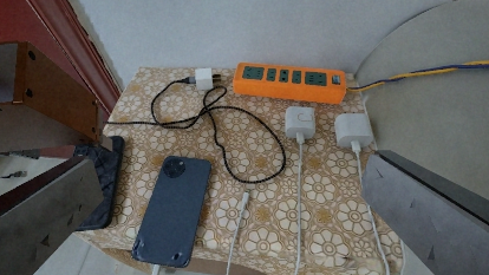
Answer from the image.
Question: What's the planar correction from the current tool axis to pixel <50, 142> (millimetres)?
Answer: Left: 161 mm, down: 31 mm.

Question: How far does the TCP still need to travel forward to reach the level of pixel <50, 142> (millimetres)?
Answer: About 124 mm.

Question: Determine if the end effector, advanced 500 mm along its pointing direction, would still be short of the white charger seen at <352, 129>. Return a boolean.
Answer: False

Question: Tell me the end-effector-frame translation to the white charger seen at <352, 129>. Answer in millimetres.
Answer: Right: 169 mm, down: 54 mm, forward: 253 mm.

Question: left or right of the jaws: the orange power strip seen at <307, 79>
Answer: Right.

